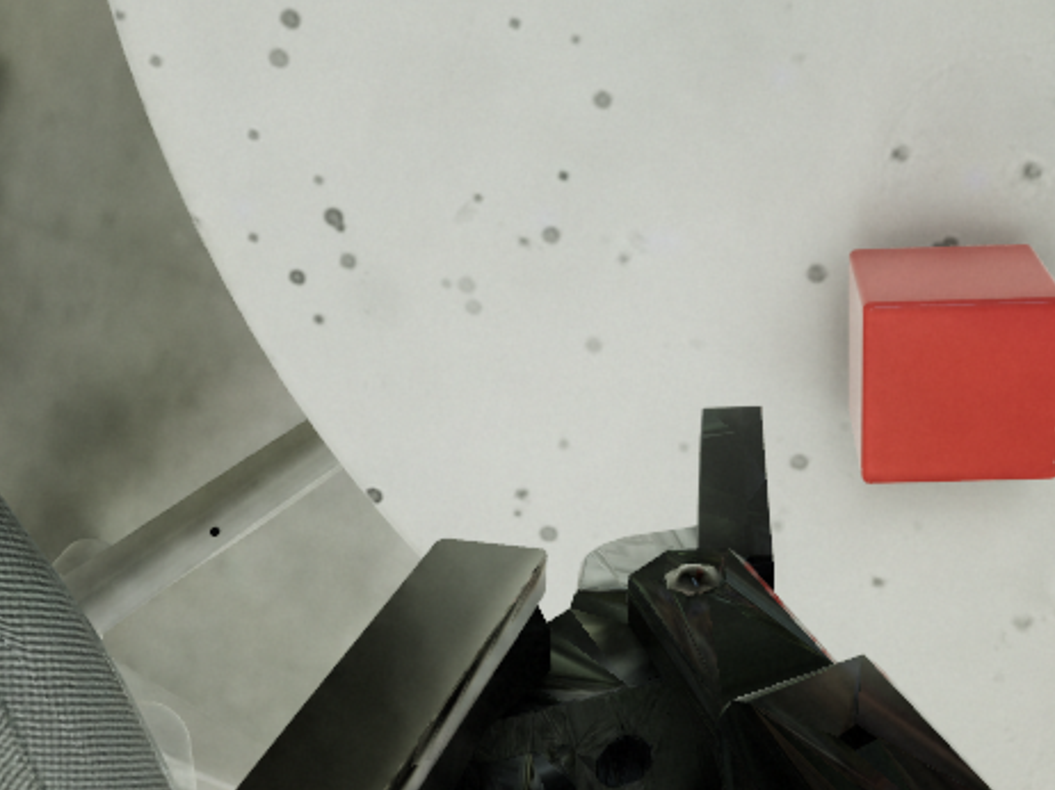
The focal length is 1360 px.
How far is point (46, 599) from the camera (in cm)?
39.8
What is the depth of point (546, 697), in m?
0.114
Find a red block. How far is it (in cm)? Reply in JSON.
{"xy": [941, 393], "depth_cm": 20.2}
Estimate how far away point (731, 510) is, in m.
0.138
